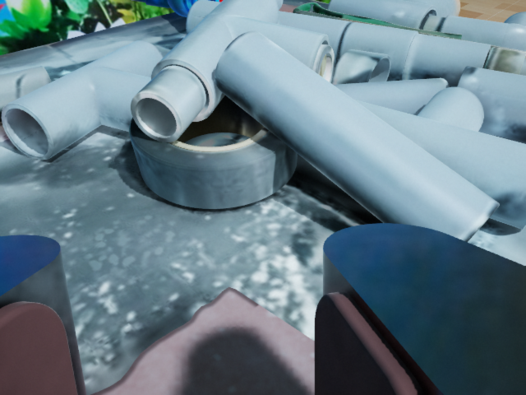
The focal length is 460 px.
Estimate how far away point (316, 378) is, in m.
0.067
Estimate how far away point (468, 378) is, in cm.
4.0
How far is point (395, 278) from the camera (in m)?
0.058
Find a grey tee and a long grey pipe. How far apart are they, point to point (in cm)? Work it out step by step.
Grey tee: pixel (24, 120), depth: about 19.9 cm
Long grey pipe: pixel (334, 149), depth: about 14.3 cm
Difference across the image: about 12.6 cm
Depth difference = 19.9 - 14.3 = 5.6 cm
Straight-line distance = sqrt(difference across the image^2 + depth difference^2) = sqrt(12.6^2 + 5.6^2) = 13.8 cm
